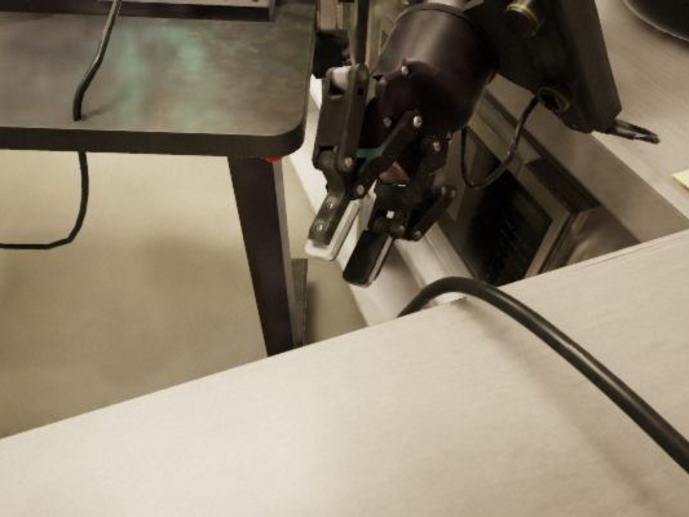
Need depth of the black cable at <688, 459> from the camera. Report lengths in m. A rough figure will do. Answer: 0.16 metres
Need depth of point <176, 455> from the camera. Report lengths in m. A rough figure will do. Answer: 0.20 metres
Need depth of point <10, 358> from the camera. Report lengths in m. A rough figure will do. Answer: 1.23 metres
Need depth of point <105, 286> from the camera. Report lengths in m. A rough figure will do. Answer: 1.39 metres
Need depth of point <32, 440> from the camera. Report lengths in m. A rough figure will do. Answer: 0.20 metres
